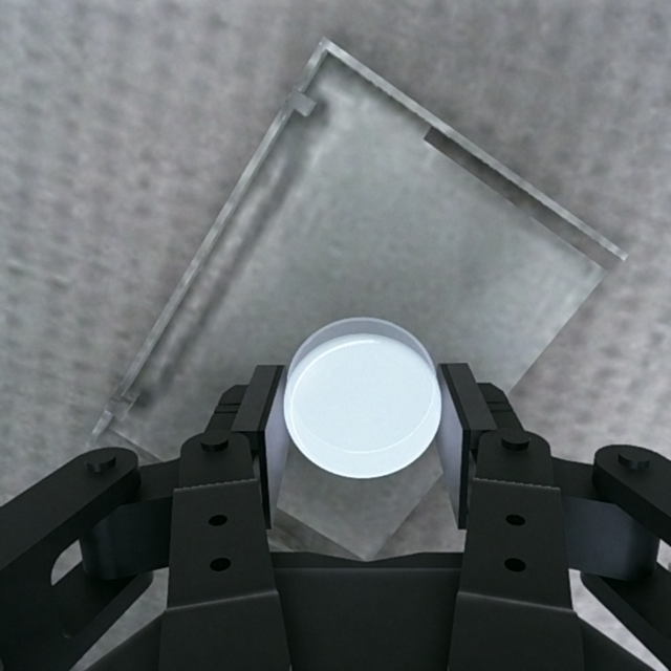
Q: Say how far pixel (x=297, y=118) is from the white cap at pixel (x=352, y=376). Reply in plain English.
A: Close to 7.7 cm.
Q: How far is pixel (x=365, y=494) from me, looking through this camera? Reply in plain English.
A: The camera is 21.8 cm from pixel (x=365, y=494).
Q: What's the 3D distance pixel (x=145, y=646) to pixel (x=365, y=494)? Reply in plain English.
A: I'd say 14.9 cm.
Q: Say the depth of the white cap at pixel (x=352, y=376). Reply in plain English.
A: Maybe 14.7 cm.
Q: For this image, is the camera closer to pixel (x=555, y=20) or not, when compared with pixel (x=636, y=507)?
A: nope
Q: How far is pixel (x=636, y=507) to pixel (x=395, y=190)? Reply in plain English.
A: Around 11.2 cm, point to point.
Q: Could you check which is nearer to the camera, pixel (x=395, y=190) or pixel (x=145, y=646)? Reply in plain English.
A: Pixel (x=145, y=646) is closest.
